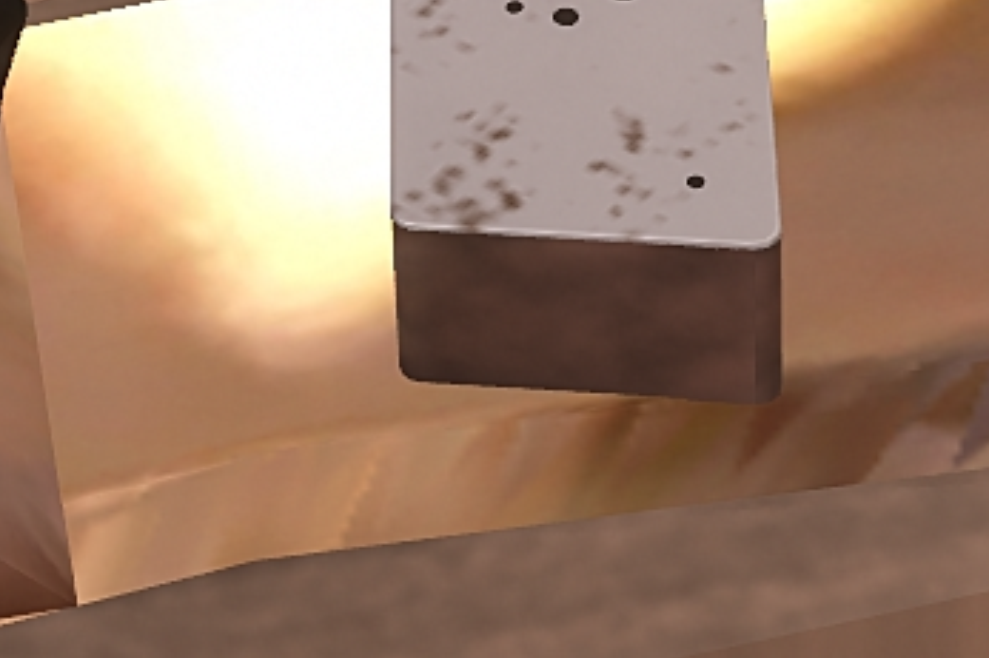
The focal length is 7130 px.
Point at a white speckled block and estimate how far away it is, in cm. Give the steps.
Position in the image: (599, 86)
Opposite edges: (390, 64), (769, 64)
Apparent span = 769 - 390 = 379 px
True span ~ 6.1 cm
Distance = focal length * true span / apparent span = 7130 * 6.1 / 379 = 114.8 cm
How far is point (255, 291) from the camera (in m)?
1.163
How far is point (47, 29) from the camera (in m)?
1.211
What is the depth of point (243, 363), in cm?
115.1
